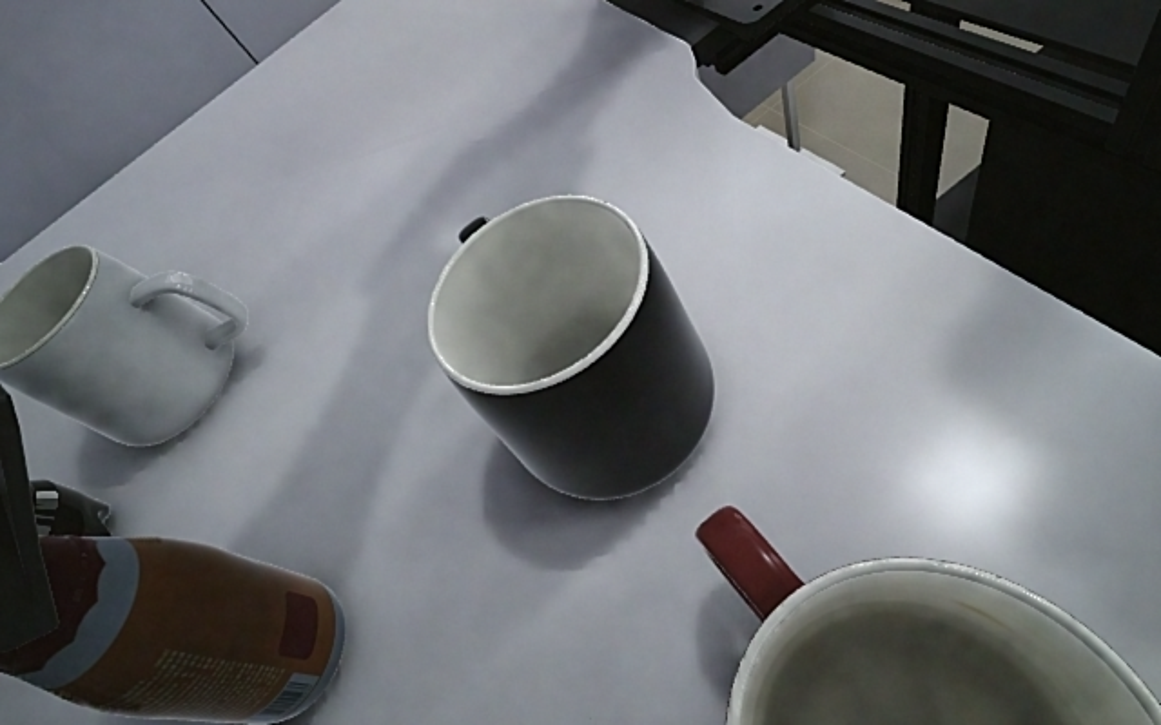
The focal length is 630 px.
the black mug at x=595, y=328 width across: 80 mm
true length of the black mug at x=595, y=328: 119 mm
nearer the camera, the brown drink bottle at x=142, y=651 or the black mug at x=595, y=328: the brown drink bottle
